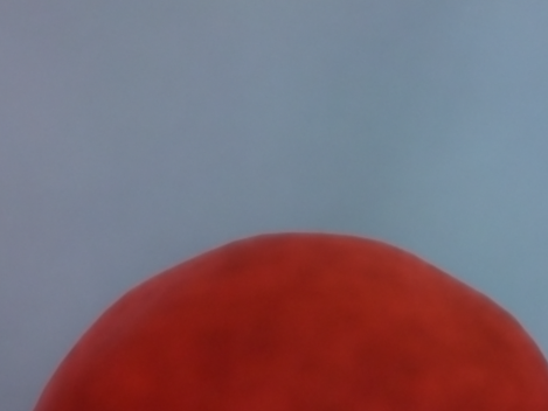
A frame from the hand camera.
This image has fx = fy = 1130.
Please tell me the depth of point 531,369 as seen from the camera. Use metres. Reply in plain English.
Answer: 0.140 meters.
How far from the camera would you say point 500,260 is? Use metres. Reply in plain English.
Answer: Around 0.274 meters.
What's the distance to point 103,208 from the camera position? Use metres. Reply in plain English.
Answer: Its depth is about 0.273 meters.
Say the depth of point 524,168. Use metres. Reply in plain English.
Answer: That's 0.270 meters.
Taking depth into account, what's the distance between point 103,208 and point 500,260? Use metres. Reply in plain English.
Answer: Around 0.097 meters, point to point.
